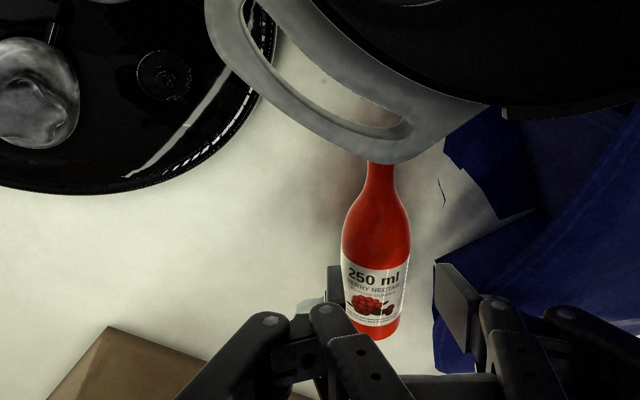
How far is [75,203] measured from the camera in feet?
0.519

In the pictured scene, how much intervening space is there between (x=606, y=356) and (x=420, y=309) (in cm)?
13.4

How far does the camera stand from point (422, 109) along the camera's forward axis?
71 mm

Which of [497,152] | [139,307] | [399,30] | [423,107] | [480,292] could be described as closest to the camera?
[423,107]

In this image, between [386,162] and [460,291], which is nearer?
[386,162]

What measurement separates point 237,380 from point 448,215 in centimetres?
13.8

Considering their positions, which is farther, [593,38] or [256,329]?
[256,329]

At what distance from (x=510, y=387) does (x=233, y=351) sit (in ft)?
0.226

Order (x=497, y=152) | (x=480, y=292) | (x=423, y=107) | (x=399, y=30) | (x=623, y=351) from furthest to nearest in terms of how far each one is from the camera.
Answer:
(x=497, y=152) > (x=480, y=292) > (x=399, y=30) > (x=623, y=351) > (x=423, y=107)

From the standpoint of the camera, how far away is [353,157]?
16.3 cm

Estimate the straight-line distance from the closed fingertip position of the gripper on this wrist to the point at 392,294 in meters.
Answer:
0.007

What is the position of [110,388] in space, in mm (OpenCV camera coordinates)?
(-105, 94, 179)

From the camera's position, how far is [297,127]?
152 millimetres

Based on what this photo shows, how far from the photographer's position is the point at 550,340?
110 mm

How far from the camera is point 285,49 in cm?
13.5

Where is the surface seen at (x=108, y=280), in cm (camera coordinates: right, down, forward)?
(-10.8, 4.1, 18.4)

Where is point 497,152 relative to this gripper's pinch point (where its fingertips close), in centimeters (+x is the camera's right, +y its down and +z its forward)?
(5.3, -6.1, 0.3)

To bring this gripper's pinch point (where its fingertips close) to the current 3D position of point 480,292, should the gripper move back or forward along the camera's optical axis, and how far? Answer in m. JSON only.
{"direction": "back", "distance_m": 0.019}

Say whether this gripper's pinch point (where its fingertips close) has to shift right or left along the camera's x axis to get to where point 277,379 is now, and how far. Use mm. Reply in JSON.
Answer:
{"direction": "left", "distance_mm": 45}

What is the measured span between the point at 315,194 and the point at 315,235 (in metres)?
0.025

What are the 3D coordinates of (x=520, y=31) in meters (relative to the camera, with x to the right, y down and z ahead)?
(0.055, -0.046, 0.099)

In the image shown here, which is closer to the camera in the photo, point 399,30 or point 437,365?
point 399,30

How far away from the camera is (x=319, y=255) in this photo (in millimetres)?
193

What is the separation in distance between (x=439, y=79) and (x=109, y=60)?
9.2 centimetres

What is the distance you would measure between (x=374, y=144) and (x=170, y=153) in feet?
0.291

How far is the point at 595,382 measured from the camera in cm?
11.0

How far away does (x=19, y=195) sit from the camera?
6.02 inches
